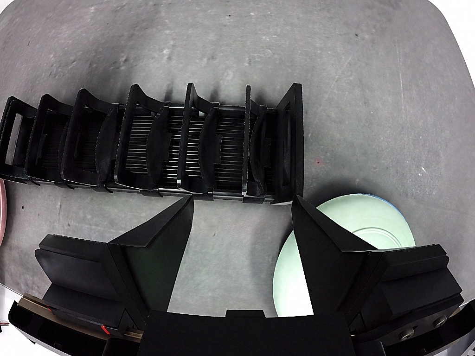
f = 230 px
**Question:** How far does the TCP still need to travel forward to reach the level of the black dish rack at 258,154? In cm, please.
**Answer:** 13.6 cm.

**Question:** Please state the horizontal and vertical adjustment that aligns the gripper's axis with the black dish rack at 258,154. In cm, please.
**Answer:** Right by 1.7 cm and down by 2.6 cm.

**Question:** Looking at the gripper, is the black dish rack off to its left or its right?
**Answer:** Right.

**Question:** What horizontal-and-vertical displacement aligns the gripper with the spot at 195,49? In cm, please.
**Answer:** Left by 7.1 cm and up by 9.7 cm.

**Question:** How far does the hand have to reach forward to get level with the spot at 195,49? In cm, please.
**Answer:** 25.0 cm.

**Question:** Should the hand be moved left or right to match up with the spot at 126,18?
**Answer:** Left.

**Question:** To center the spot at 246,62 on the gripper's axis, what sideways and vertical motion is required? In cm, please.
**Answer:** Right by 0.4 cm and up by 7.5 cm.

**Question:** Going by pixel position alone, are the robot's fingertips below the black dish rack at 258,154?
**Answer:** Yes.

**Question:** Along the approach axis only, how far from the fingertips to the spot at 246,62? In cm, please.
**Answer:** 23.8 cm.

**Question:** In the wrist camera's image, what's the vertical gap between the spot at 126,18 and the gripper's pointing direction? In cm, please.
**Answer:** Up by 17.5 cm.

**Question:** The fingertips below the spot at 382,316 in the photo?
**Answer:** No.

